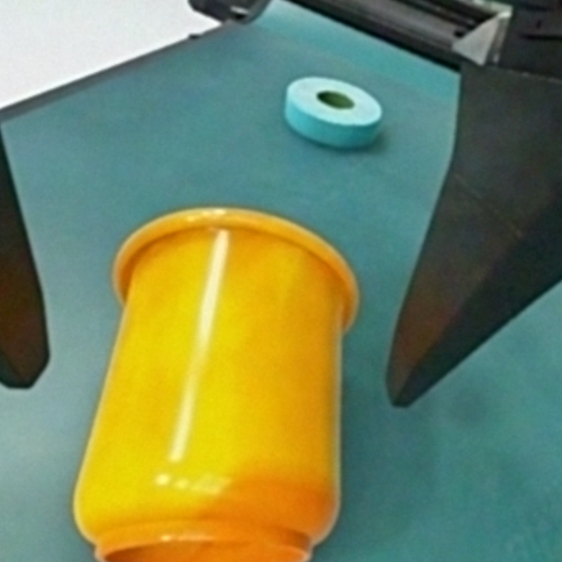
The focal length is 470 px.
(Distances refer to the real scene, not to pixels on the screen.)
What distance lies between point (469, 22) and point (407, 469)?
47.8 centimetres

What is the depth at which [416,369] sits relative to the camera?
0.09 meters

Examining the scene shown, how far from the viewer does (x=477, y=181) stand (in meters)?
0.08

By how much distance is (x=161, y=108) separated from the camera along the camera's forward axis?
0.26 meters

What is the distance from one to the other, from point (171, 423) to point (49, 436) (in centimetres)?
6.5

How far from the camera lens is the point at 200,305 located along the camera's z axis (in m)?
0.09

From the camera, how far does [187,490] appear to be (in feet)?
0.24

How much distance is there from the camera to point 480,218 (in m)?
0.08

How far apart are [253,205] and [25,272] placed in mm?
120

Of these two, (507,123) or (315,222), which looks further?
(315,222)

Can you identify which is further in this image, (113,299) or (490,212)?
(113,299)

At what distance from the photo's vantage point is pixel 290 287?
3.95 inches

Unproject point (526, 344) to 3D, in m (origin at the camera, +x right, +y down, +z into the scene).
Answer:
(0.096, 0.025, 0.167)

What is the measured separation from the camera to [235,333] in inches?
3.52

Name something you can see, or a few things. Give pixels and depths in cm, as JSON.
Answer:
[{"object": "orange cup", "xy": [223, 415], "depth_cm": 7.9}]

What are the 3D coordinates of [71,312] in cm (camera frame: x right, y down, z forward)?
(-6.2, 1.1, 15.7)

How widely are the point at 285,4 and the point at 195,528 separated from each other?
1.286ft

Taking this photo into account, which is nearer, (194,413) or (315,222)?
(194,413)
